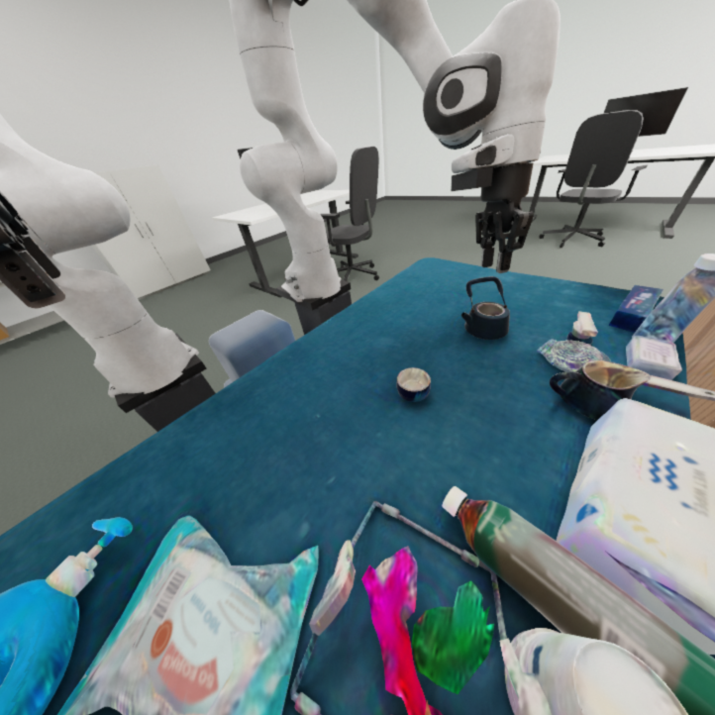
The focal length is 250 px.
Tell me how far into the scene the black pitcher located at (608, 382) sits, measured from the camera. 0.43 metres
What's the camera depth reading for the colourful toy located at (398, 599)? 0.25 metres
whether the spot at pixel (246, 613) is farther from the viewer than the clear bottle located at (671, 318)
Reply YES or NO. NO
what depth is the spot at pixel (602, 424) at 0.35 metres
